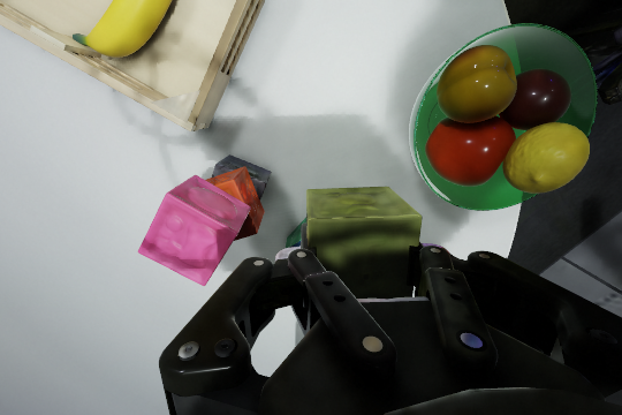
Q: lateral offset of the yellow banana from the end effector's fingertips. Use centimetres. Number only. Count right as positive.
-18.4
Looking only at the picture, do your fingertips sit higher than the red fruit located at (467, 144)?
no
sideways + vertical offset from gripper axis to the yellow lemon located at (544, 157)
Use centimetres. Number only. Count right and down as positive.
16.6, -3.6
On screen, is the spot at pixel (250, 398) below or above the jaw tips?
below
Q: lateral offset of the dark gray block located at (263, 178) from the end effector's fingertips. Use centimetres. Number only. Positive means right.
-7.0
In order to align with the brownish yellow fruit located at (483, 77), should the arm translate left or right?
right
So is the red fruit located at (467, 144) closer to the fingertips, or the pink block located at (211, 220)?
pink block
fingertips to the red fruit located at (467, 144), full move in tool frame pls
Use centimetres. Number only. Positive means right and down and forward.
12.2, -4.2, 10.1
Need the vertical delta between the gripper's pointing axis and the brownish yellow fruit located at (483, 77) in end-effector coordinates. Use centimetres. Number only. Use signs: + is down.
-9.5
